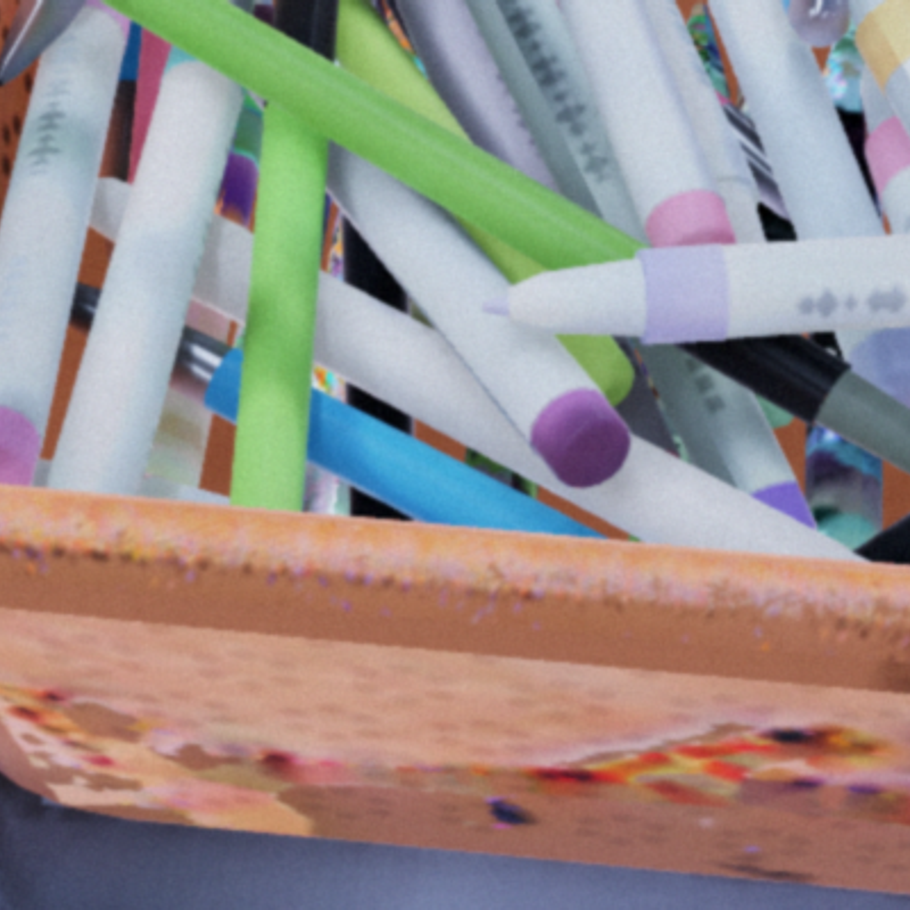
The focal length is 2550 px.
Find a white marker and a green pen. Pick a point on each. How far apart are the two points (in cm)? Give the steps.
White marker: at (128, 353), depth ≈ 29.8 cm
Green pen: at (547, 230), depth ≈ 31.0 cm
Gap across the image ≈ 5.2 cm
Depth gap = 31.0 − 29.8 = 1.2 cm
Total distance = √(gap across the image² + depth gap²) = √(5.2² + 1.2²) = 5.3 cm
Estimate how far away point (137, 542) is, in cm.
21.4
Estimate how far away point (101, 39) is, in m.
0.35
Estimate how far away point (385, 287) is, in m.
0.33
